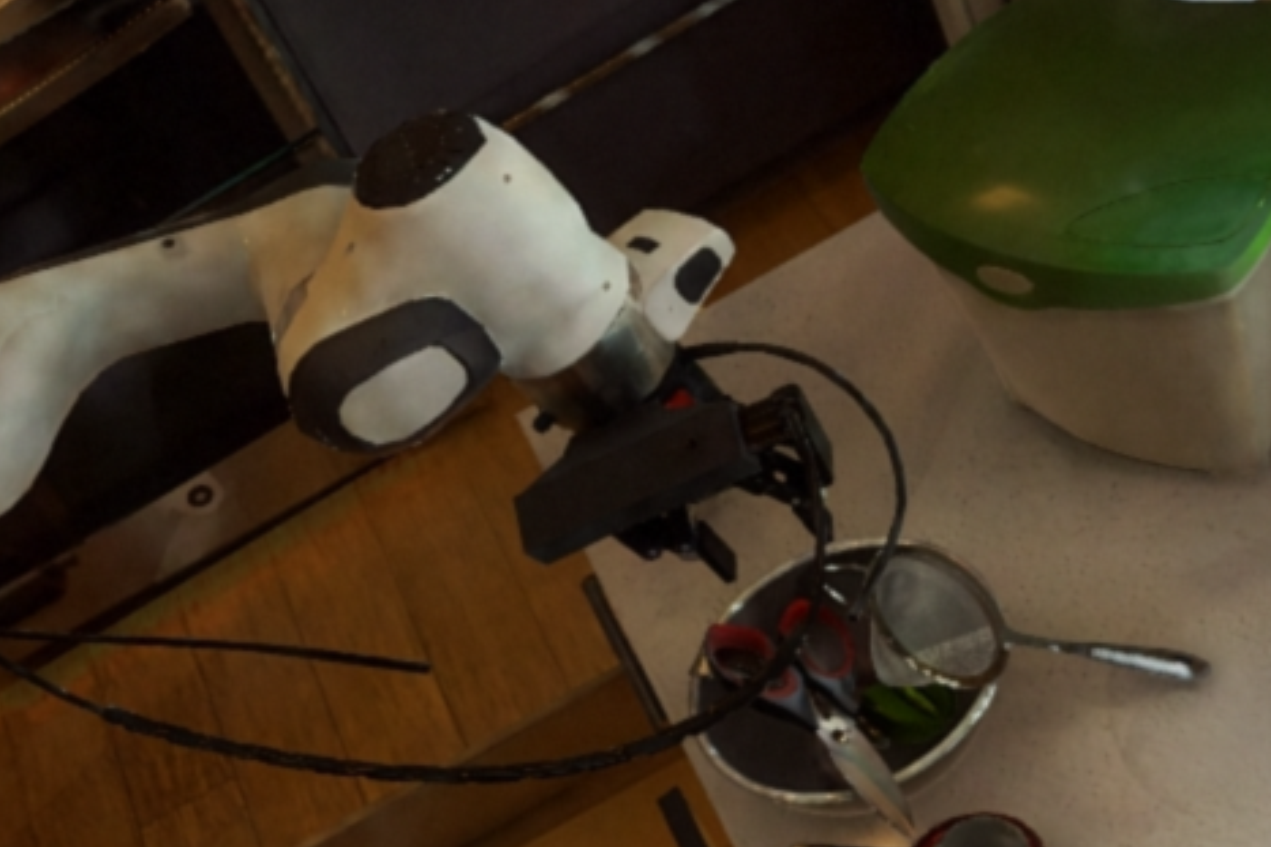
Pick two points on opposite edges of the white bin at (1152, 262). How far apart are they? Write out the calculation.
Physical size ~ 29.0 cm
Edge pixels: (1020, 408), (1224, 0)
Apparent size = sqrt((1224 - 1020)**2 + (408 - 0)**2) = 456 px
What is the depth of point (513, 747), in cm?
209.3
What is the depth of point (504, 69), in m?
3.056
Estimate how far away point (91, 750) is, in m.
3.312
